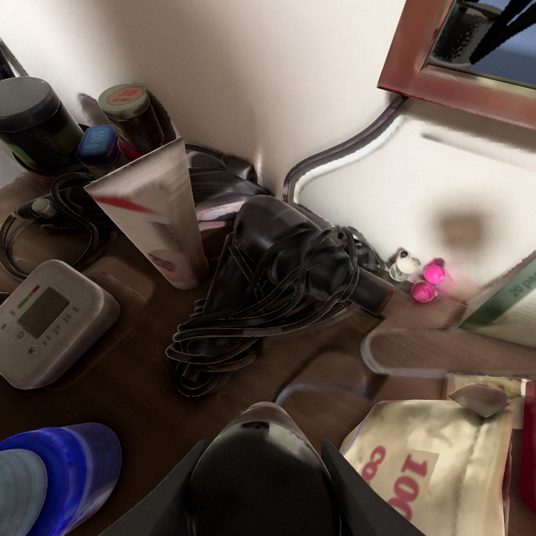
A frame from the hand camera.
Q: gripper to the white blood pressure monitor at pixel 38,307: go left or go right?
A: left
Q: Is the blue jar at pixel 109,463 found on the right side of the jaws from the camera's view?
A: No
Q: Forward distance along the approach axis, fingertips to the white blood pressure monitor at pixel 38,307? Report lengths in cm. No need to be exact. Number only.
A: 15
Q: Does the TCP fall short of the black hair dryer at pixel 273,239 after 36 centimeters along its heading?
A: No
